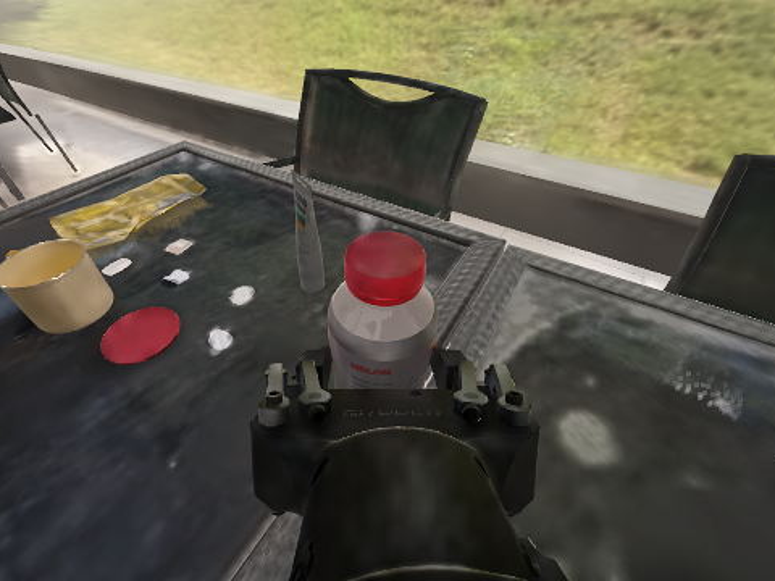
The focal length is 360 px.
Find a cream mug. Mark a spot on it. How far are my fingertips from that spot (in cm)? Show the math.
Where the fingertips would meet: at (379, 346), depth ≈ 23.3 cm
Cream mug: at (49, 284), depth ≈ 40.3 cm
Forward = object depth - fingertip depth = 40.3 - 23.3 = 17.0 cm
Right of the fingertips ≈ -36.0 cm
Down from the fingertips ≈ -4.2 cm
Straight-line distance = √(forward² + right² + down²) = √(17.0² + (-36.0)² + (-4.2)²) = 40.0 cm
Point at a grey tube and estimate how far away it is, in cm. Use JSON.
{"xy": [305, 270], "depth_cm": 47.4}
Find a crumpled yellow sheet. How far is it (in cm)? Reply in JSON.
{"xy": [144, 200], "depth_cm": 66.7}
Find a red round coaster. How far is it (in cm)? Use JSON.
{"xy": [120, 344], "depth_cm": 43.5}
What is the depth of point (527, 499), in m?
0.11
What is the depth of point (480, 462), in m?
0.09
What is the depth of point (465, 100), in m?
0.74
